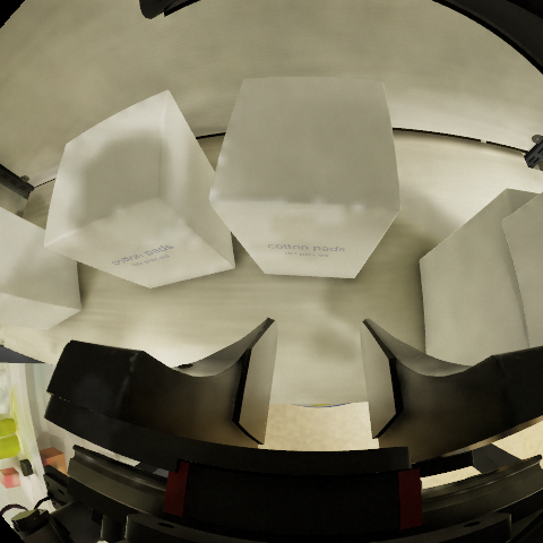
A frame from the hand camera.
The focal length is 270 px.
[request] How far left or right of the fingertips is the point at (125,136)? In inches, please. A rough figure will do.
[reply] 5 inches left
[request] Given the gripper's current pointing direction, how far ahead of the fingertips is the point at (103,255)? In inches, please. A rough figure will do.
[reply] 1 inch
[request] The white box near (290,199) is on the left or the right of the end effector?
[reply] left
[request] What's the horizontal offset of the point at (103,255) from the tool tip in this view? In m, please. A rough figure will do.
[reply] 0.15 meters left
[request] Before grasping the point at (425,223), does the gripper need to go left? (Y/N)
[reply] N
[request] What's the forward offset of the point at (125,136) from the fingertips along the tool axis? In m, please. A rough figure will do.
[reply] 0.06 meters
